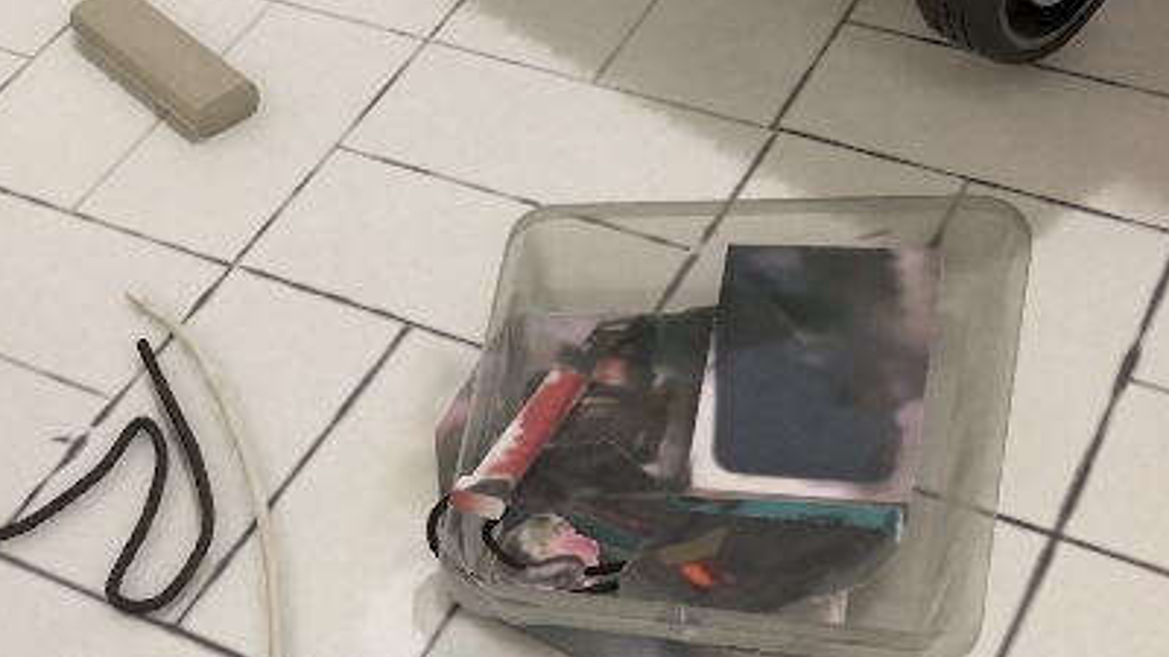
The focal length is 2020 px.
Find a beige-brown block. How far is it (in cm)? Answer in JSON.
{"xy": [220, 106], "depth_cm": 106.3}
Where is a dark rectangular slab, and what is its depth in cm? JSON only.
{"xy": [819, 381], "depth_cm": 85.3}
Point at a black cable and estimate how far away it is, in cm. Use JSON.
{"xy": [162, 445], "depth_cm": 90.7}
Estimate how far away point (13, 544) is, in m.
0.88
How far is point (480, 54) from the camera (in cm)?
109.9
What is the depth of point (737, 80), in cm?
105.8
